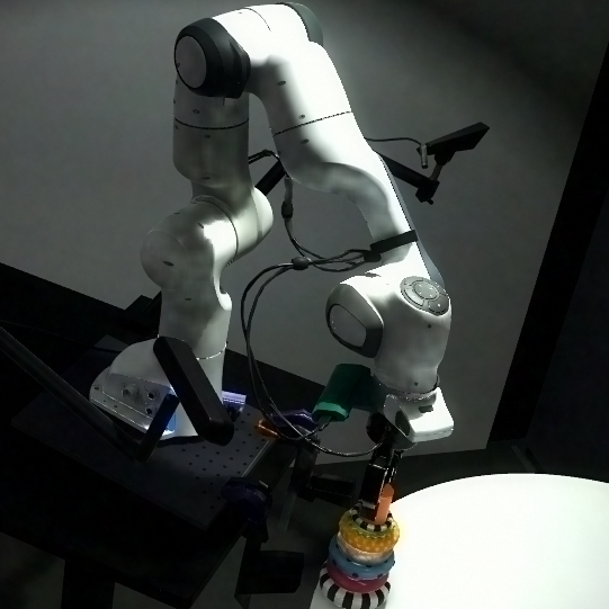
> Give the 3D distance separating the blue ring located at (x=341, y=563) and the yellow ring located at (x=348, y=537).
~0.05 metres
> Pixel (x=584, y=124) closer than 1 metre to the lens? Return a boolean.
false
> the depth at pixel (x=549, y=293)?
~3.81 metres
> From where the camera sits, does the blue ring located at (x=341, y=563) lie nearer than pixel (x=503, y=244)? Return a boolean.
true
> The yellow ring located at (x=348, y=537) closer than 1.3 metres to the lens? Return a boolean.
false
